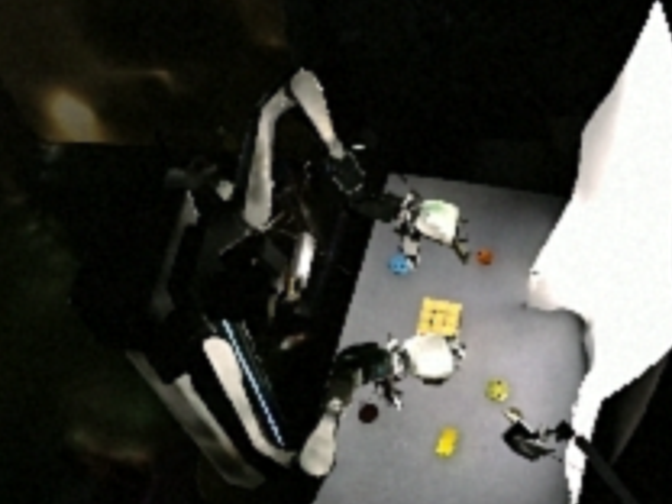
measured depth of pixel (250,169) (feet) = 4.5
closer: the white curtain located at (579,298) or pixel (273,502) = white curtain located at (579,298)
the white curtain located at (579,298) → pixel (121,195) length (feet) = 3.3
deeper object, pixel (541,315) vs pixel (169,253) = pixel (541,315)
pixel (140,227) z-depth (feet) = 4.1
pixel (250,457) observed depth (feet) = 3.5
